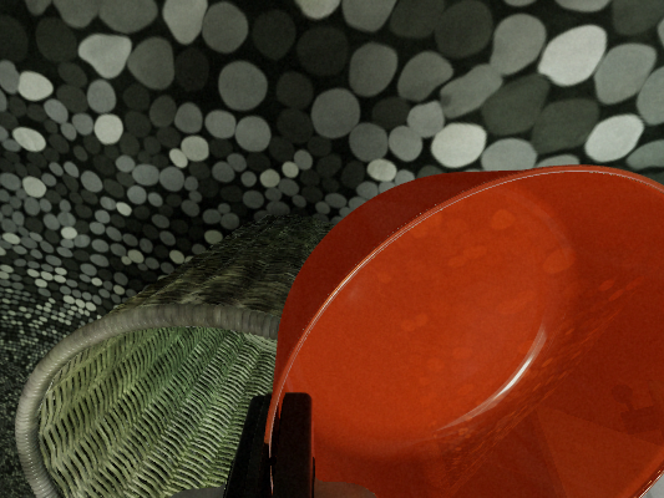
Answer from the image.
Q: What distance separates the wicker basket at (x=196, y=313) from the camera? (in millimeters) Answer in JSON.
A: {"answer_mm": 227}
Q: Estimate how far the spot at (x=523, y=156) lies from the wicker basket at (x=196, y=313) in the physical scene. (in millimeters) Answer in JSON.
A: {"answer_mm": 318}
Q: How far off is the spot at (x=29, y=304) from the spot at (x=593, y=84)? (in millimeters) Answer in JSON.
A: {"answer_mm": 691}
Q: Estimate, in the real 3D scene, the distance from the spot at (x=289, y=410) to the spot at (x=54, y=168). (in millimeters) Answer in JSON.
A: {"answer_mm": 485}
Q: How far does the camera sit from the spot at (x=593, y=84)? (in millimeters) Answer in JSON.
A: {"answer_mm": 364}
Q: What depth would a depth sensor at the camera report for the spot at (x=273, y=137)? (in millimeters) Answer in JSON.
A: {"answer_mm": 434}
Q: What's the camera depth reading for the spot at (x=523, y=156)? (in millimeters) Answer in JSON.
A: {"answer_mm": 404}
